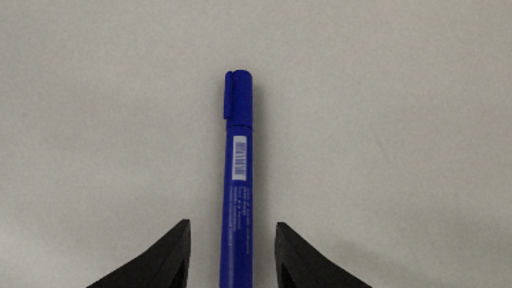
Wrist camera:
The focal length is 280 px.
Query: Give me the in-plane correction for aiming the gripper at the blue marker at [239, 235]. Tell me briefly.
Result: Go 0.4 cm right and 2.0 cm down.
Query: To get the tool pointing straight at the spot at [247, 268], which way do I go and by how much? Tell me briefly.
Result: 0.8 cm right and 3.2 cm down.
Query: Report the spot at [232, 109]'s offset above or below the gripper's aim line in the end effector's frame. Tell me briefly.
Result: You'd move 2.9 cm up.
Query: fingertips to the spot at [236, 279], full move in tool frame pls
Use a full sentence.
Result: The gripper should go 0.2 cm right, 3.4 cm down and 0.9 cm forward.
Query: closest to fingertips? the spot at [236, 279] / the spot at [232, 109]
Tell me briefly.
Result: The spot at [236, 279] is the nearer one.
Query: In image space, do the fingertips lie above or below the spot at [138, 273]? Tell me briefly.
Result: The fingertips appear above the spot at [138, 273] in the image.
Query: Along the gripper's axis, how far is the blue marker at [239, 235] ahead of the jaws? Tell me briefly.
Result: Roughly 2.3 cm.
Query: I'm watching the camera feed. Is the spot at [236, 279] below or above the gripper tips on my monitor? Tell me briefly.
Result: The spot at [236, 279] appears below the gripper tips in the 2D image.
